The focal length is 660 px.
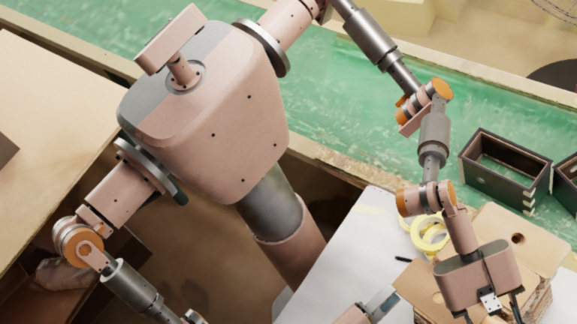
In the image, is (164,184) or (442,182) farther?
(164,184)

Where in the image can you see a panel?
[548,250]

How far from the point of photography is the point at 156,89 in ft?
4.479

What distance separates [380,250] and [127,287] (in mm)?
701

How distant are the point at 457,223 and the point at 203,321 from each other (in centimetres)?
68.3

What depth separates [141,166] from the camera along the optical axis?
53.53 inches

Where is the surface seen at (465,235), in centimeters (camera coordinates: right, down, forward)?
(30.8, 12.9, 115.4)

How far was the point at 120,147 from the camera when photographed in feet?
4.420

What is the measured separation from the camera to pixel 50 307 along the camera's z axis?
2.604 metres

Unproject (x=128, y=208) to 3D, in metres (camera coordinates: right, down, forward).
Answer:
(-0.325, 0.094, 1.343)

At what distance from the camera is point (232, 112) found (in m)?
1.347

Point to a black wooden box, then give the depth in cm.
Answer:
(539, 187), 167.3 cm

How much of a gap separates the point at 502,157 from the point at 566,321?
0.463m

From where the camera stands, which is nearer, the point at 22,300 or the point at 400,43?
the point at 400,43

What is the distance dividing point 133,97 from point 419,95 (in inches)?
23.60

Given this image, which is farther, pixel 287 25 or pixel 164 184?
pixel 287 25

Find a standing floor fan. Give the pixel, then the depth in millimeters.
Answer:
(565, 13), 1934 millimeters

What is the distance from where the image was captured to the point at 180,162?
132.7 cm

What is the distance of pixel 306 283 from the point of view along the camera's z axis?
1.809 m

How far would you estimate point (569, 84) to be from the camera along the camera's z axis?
269.2 cm
